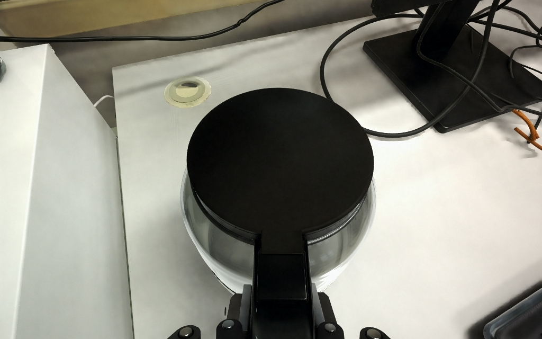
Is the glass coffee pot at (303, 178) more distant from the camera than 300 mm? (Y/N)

N

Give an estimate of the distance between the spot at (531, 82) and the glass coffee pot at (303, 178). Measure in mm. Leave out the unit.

564

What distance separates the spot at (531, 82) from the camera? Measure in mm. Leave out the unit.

475

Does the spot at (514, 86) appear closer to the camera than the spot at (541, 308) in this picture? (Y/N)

N

